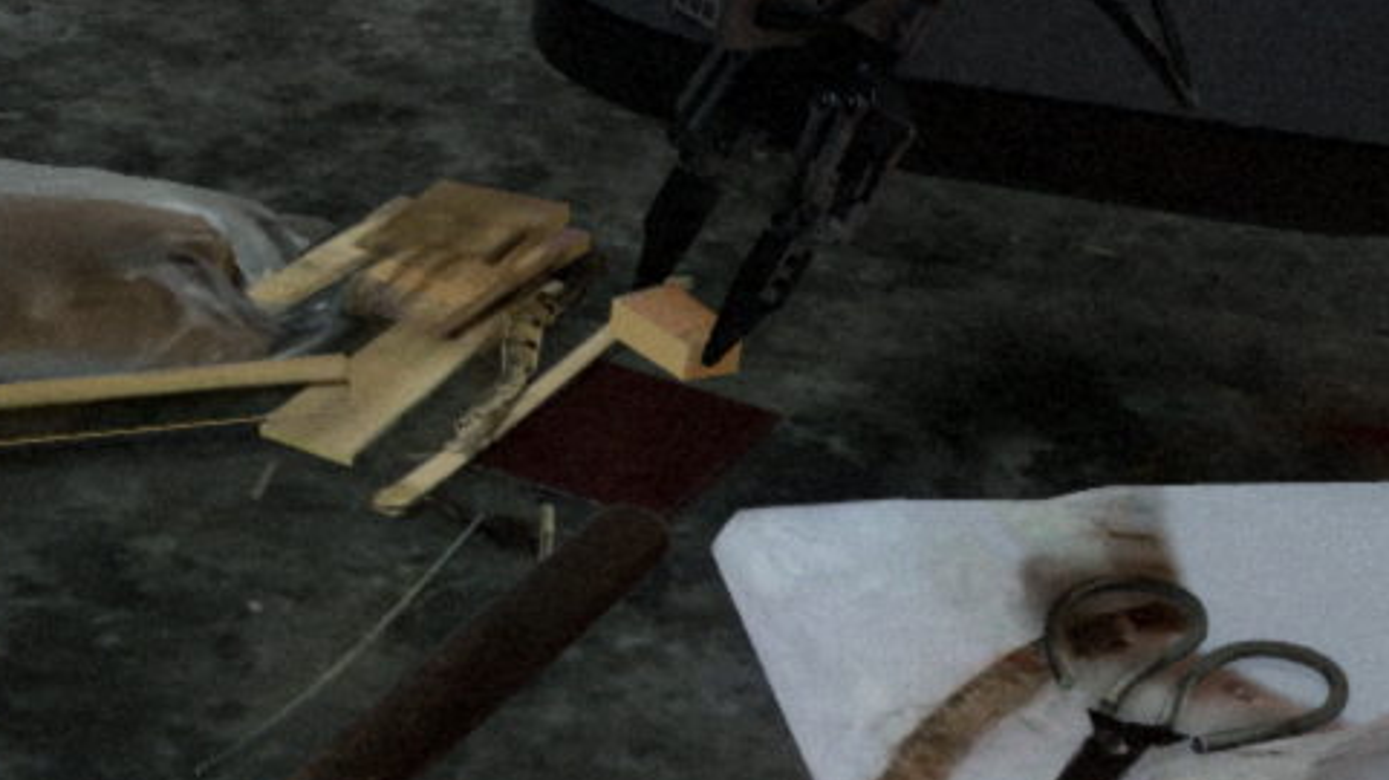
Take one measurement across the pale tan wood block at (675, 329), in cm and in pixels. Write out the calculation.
Physical size ≈ 5.7 cm
Endpoints: (621, 294), (735, 369)
Size in pixels = √((735 − 621)² + (369 − 294)²) = 136 px
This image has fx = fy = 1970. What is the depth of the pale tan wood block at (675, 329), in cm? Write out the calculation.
Depth = focal length × physical size / size in pixels = 1970 × 5.7 / 136 = 82.6 cm
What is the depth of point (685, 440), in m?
0.90
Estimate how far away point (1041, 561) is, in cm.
83.6
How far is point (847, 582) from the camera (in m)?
0.81
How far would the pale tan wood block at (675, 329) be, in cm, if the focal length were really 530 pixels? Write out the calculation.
Depth = focal length × physical size / size in pixels = 530 × 5.7 / 136 = 22.2 cm
